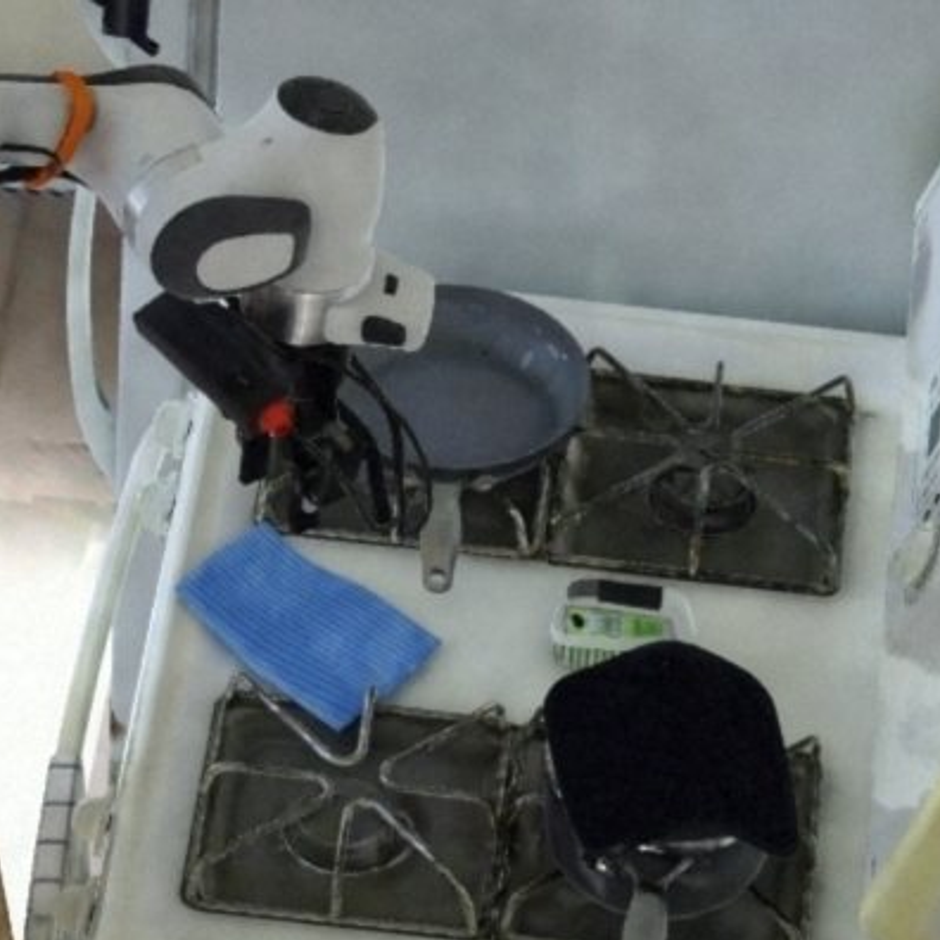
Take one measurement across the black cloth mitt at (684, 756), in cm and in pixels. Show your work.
Physical span ≈ 16.7 cm
Edges: (555, 780), (783, 738)
Span in pixels = sqrt((783 - 555)^2 + (780 - 738)^2) = 232 px
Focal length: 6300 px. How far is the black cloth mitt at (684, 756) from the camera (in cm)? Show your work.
Depth = focal length * physical span / span in pixels = 6300 * 16.7 / 232 = 453.5 cm
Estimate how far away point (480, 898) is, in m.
4.448
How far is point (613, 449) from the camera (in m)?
4.811
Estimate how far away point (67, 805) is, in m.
4.650
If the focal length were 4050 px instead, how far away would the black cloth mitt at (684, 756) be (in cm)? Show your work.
Depth = focal length * physical span / span in pixels = 4050 * 16.7 / 232 = 291.5 cm
